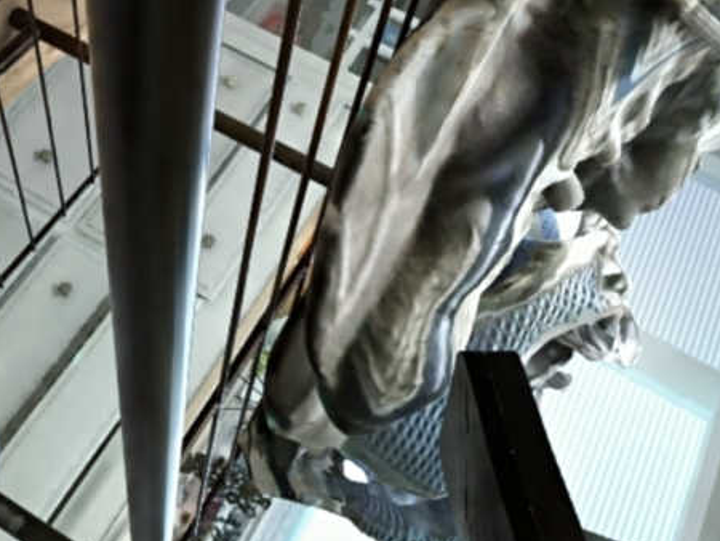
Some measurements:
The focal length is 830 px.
- Which is more close to camera, the surface at (176, 223) or the surface at (39, 287)?
- The surface at (176, 223)
- depth from camera for the surface at (461, 503)
- About 10.5 cm
- In terms of distance to the camera, which is greater: the surface at (421, 224) or the surface at (114, 484)?
- The surface at (114, 484)
